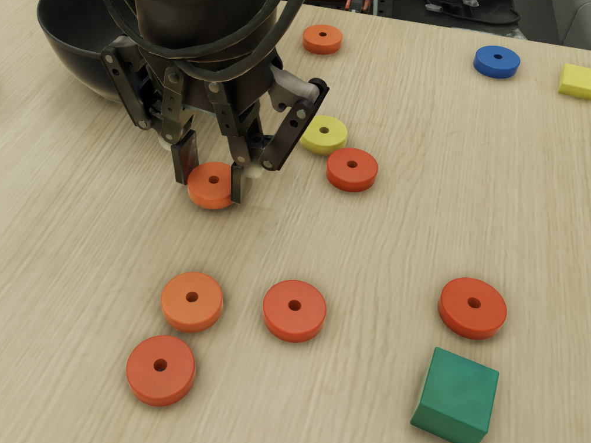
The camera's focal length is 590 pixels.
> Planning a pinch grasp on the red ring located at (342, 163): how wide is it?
3.6 cm
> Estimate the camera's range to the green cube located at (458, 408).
27.9 cm
